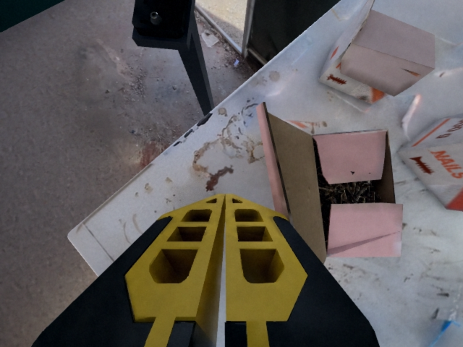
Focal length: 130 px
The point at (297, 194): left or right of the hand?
Right

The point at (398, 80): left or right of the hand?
Right

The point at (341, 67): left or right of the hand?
Right

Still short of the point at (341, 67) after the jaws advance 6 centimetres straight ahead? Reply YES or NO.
YES

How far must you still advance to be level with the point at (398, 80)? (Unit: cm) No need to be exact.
13 centimetres

